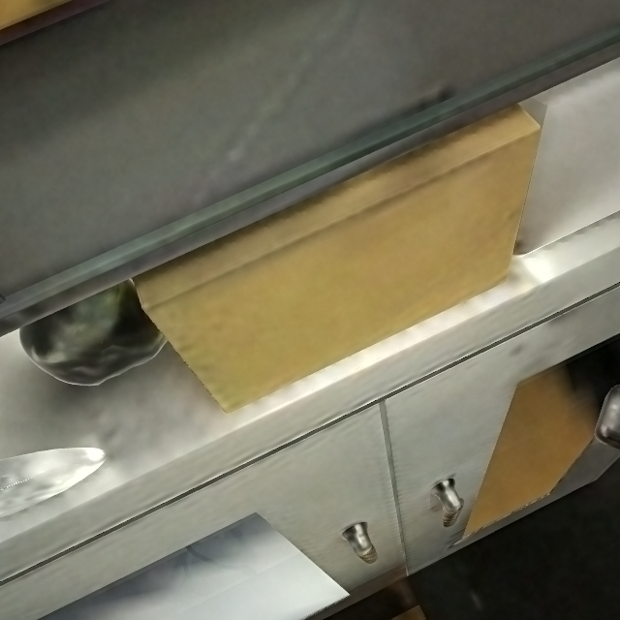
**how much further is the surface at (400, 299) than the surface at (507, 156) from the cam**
6.0 cm

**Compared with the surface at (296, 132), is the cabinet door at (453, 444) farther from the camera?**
Yes

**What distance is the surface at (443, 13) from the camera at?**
19.7 cm

